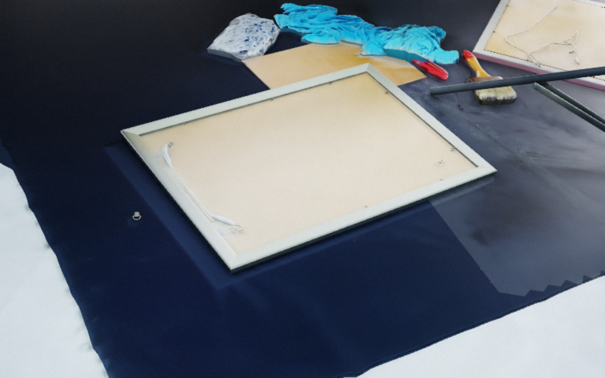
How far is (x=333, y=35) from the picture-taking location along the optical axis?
2.001 metres

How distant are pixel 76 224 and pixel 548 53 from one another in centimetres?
111.1

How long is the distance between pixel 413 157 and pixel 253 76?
1.321ft

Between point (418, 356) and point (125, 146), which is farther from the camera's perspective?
point (125, 146)

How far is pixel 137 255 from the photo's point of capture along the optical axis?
144.4cm

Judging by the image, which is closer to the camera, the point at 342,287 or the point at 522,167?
the point at 342,287

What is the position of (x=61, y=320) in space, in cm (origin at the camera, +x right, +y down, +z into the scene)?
(-35.2, 19.3, 132.5)

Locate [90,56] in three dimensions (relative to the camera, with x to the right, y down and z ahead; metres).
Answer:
(-0.443, -0.277, 1.891)

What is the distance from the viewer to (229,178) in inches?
62.71

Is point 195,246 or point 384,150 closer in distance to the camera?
point 195,246

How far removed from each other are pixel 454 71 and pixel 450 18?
237 mm

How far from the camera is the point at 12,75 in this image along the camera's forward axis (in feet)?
5.953

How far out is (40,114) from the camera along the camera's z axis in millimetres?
1719

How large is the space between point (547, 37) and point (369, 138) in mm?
611

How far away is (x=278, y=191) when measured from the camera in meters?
1.576

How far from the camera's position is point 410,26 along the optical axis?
202.8 centimetres

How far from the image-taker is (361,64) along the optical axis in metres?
1.911
